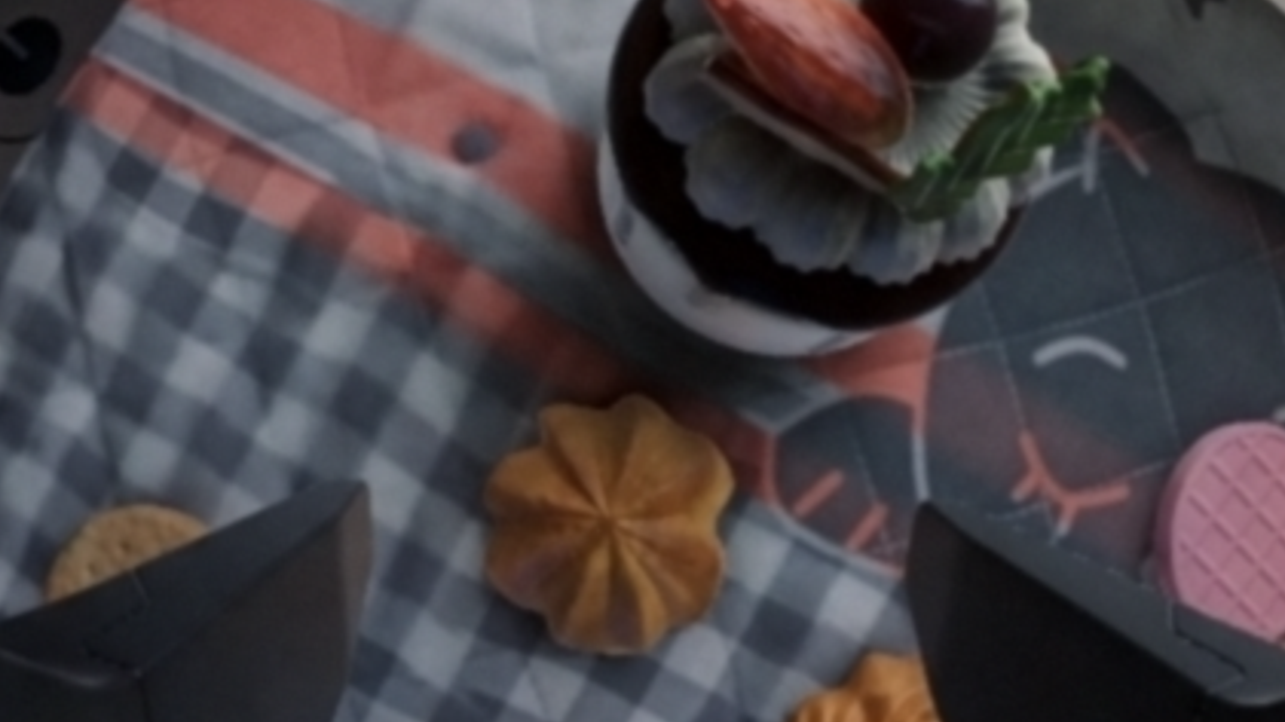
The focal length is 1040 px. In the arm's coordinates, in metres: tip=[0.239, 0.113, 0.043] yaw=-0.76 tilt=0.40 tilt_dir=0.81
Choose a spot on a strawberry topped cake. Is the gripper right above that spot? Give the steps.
Strawberry topped cake: at (812, 160)
Spot straight below the gripper: (618, 508)
Error right in the image ≈ 0.021 m
Error up in the image ≈ 0.046 m
Image right, in the arm's axes = (cos(yaw), sin(yaw)) = (cos(-0.76), sin(-0.76)) = (0.725, -0.689)
Image up, in the arm's axes = (-sin(yaw), cos(yaw)) = (0.689, 0.725)
Move = error right × image right + error up × image up = 0.021 × (0.725, -0.689) + 0.046 × (0.689, 0.725) = (0.047, 0.019) m
Target = tip + move = (0.239, 0.113) + (0.047, 0.019) = (0.286, 0.132) m
Distance to move = √(0.047² + 0.019²) = 0.051 m
Lined up (within 0.02 m)? 0.051 ≥ 0.02, so no
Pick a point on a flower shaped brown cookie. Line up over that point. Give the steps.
Flower shaped brown cookie: at (640, 546)
Spot straight below the gripper: (618, 508)
Error right in the image ≈ 0.003 m
Error up in the image ≈ -0.006 m
Image right, in the arm's axes = (cos(yaw), sin(yaw)) = (cos(-0.76), sin(-0.76)) = (0.725, -0.689)
Image up, in the arm's axes = (-sin(yaw), cos(yaw)) = (0.689, 0.725)
Move = error right × image right + error up × image up = 0.003 × (0.725, -0.689) + (-0.006) × (0.689, 0.725) = (-0.002, -0.006) m
Target = tip + move = (0.239, 0.113) + (-0.002, -0.006) = (0.237, 0.107) m
Distance to move = √((-0.002)² + (-0.006)²) = 0.006 m
Already lined up (within 0.02 m)? 0.006 < 0.02, so yes
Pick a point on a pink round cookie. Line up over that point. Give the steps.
Pink round cookie: at (1228, 494)
Spot straight below the gripper: (618, 508)
Error right in the image ≈ 0.120 m
Error up in the image ≈ 0.004 m
Image right, in the arm's axes = (cos(yaw), sin(yaw)) = (cos(-0.76), sin(-0.76)) = (0.725, -0.689)
Image up, in the arm's axes = (-sin(yaw), cos(yaw)) = (0.689, 0.725)
Move = error right × image right + error up × image up = 0.120 × (0.725, -0.689) + 0.004 × (0.689, 0.725) = (0.090, -0.080) m
Target = tip + move = (0.239, 0.113) + (0.090, -0.080) = (0.329, 0.033) m
Distance to move = √(0.090² + (-0.080)²) = 0.120 m
Already lined up (within 0.02 m)? 0.120 ≥ 0.02, so no
